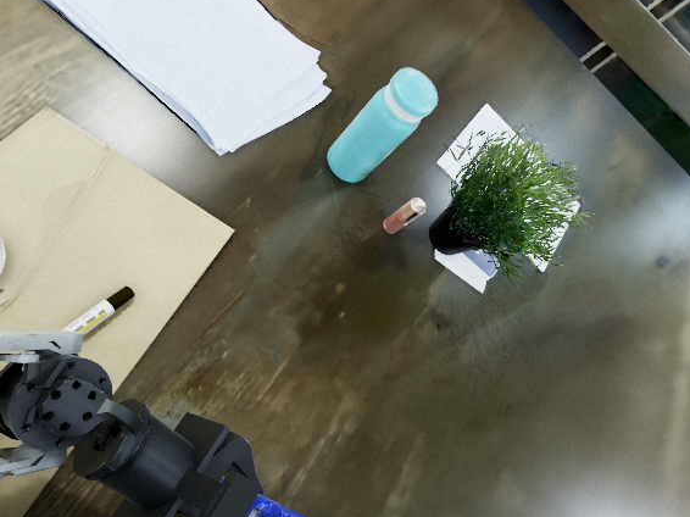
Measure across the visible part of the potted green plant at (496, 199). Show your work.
True size ≈ 17.0 cm
Edge pixels: (458, 170), (553, 242)
Apparent size = √((553 - 458)² + (242 - 170)²) = 119 px
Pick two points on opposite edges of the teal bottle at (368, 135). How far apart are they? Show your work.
True size ≈ 6.5 cm
Edge pixels: (353, 120), (387, 154)
Apparent size = √((387 - 353)² + (154 - 120)²) = 48 px
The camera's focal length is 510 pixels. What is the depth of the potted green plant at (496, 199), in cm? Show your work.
Depth = focal length · true size / apparent size = 510 · 17.0 / 119 = 72.9 cm
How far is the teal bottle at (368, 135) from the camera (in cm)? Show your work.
Depth = focal length · true size / apparent size = 510 · 6.5 / 48 = 69.1 cm
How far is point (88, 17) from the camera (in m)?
0.644
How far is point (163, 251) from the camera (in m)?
0.581
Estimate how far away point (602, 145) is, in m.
1.180
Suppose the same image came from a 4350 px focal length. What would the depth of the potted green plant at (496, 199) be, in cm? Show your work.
Depth = focal length · true size / apparent size = 4350 · 17.0 / 119 = 621.4 cm
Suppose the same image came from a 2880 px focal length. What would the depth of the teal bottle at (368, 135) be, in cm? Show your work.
Depth = focal length · true size / apparent size = 2880 · 6.5 / 48 = 390.0 cm
